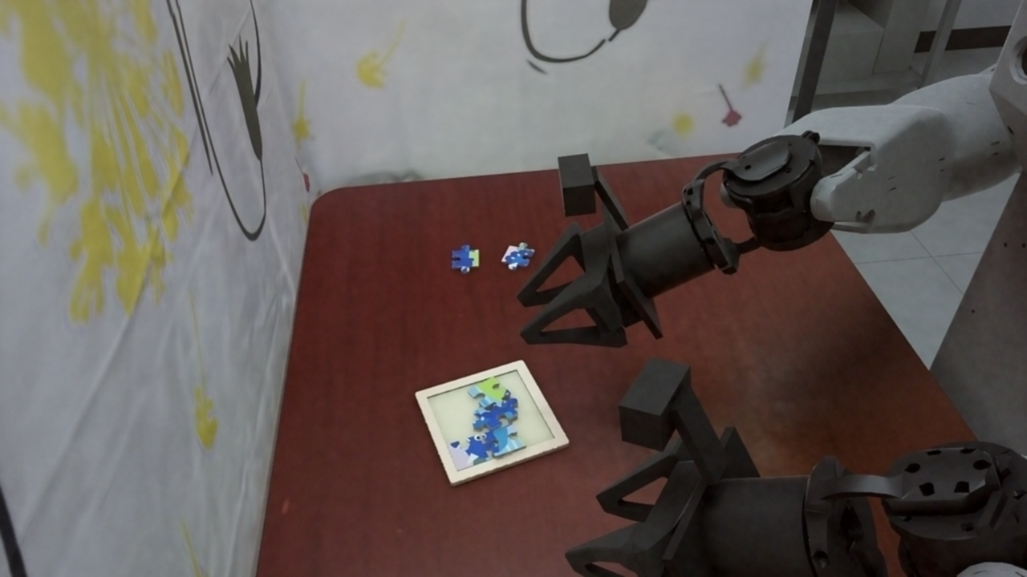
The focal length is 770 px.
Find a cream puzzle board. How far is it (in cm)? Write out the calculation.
Location: (533, 415)
Endpoints: (432, 440), (546, 400)
Apparent size = sqrt((546 - 432)^2 + (440 - 400)^2) = 121 px
True size: about 10.8 cm
Depth = focal length * true size / apparent size = 770 * 10.8 / 121 = 68.7 cm
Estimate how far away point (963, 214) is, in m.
2.15
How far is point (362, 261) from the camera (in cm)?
87.3
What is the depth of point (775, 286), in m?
0.82
